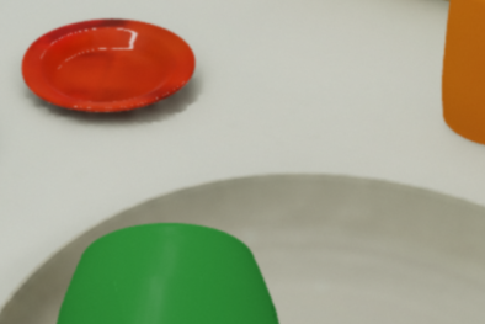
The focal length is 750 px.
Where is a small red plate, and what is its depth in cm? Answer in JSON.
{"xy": [69, 53], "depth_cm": 45.5}
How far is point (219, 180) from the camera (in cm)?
30.6
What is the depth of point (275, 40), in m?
0.491
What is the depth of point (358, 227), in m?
0.317
